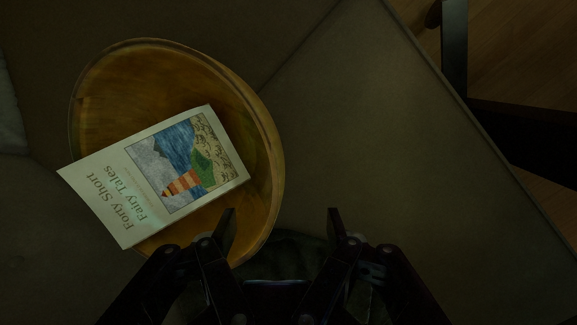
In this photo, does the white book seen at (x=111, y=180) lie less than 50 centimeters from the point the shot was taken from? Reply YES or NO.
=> YES.
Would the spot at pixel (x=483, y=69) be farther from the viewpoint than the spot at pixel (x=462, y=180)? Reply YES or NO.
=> YES.
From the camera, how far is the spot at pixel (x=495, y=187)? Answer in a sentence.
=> In this image, the depth of the spot at pixel (x=495, y=187) is roughly 40.1 centimeters.
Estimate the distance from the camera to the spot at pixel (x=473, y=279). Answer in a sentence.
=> The spot at pixel (x=473, y=279) lies at roughly 46.4 centimeters from the camera.
